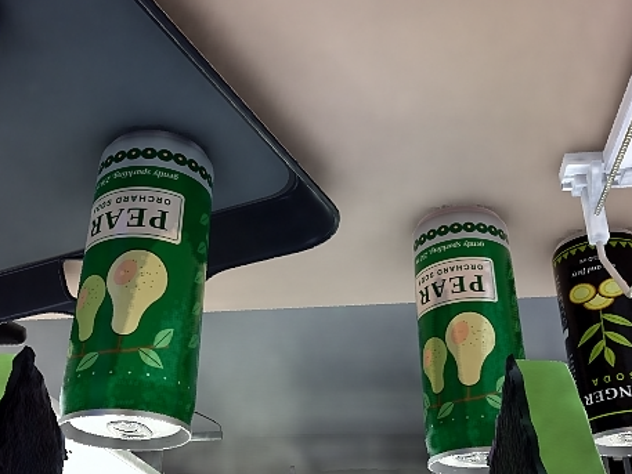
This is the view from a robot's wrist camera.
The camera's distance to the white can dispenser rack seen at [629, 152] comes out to 34.4 cm.
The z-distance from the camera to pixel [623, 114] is 32.3 cm.
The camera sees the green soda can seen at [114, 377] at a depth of 27.8 cm.
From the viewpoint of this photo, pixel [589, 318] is 39.8 cm away.
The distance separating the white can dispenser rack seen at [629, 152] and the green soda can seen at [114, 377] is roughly 24.4 cm.
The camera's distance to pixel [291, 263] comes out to 45.9 cm.
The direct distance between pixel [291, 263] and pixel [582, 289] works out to 16.7 cm.
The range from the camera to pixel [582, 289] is 40.7 cm.
